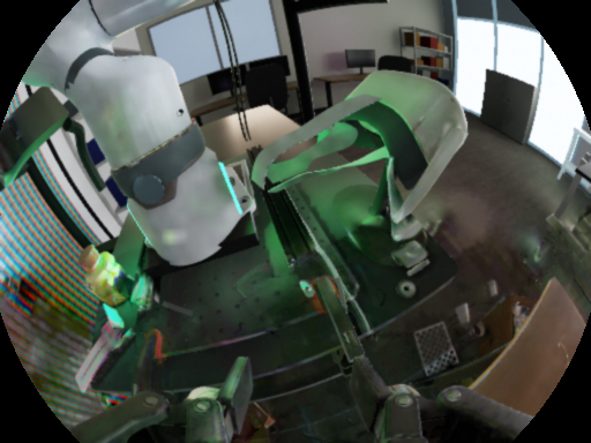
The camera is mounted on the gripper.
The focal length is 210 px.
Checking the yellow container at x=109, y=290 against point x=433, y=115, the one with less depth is point x=433, y=115.
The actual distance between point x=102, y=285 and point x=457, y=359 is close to 139 cm.
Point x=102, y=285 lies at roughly 23 cm from the camera.
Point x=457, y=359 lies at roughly 71 cm from the camera.
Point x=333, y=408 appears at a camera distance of 70 cm.
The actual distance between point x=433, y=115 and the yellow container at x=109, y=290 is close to 48 cm.
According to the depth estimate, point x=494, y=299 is 85 cm from the camera.
